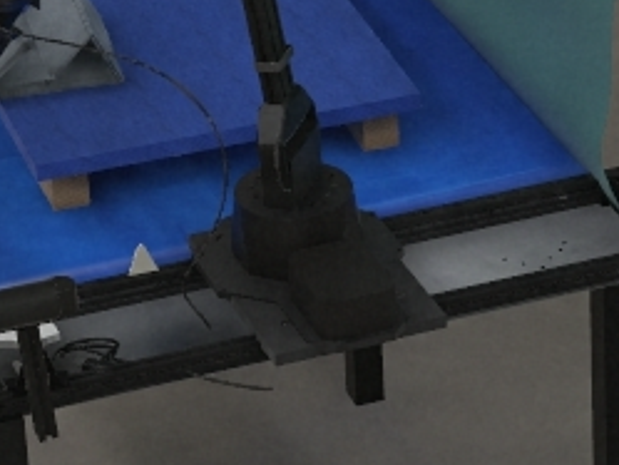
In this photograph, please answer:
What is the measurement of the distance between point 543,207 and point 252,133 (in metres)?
0.325

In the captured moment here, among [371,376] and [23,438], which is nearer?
[23,438]

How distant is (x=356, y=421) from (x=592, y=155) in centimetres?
114.8

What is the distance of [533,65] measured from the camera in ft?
14.743

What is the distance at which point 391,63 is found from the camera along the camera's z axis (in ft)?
14.990

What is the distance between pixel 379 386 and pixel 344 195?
4.152 feet

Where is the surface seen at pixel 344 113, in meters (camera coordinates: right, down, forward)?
(0.038, -0.129, 4.485)

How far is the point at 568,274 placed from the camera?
4245 millimetres

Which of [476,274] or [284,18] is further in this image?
[284,18]

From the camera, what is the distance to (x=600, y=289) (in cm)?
448.2

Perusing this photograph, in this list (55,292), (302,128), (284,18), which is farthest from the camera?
(284,18)

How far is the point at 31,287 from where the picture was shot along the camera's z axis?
3.985 m

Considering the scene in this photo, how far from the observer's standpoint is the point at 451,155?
14.844ft

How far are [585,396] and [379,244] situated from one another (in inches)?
48.66

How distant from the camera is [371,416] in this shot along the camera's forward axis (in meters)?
5.456

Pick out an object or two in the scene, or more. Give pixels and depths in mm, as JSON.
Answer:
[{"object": "black cable", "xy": [90, 341], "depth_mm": 4214}]

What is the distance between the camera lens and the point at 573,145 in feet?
14.575

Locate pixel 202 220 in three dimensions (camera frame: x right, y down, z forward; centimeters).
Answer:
(-11.4, -1.3, 442.3)
